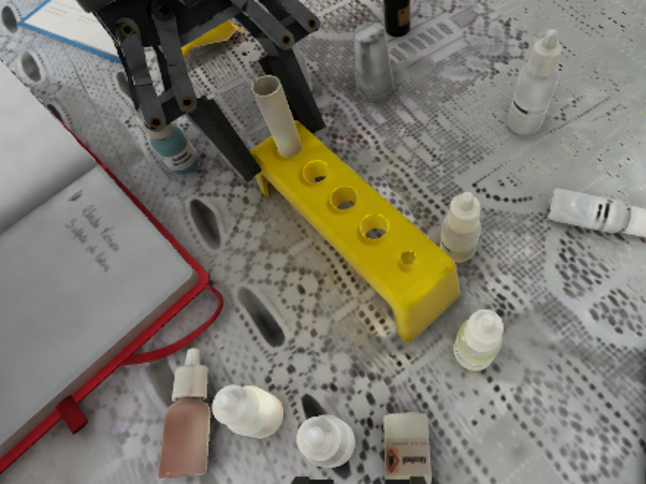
Q1. How far into the scene is the pink dropper bottle at (185, 456), counting from the camera?
A1. It's about 0.255 m away.

Q2. Camera-wise, the small beaker at (372, 46) or the white dropper bottle at (579, 204), which is closer?
A2. That would be the white dropper bottle.

Q3. Could you tell me how far apart the small beaker at (372, 46) and the yellow test tube rack at (433, 272) really are?
A3. About 0.181 m.

Q4. Which lies at a shorter distance from the camera: pixel (118, 464) or pixel (505, 106)?
A4. Closer: pixel (118, 464)

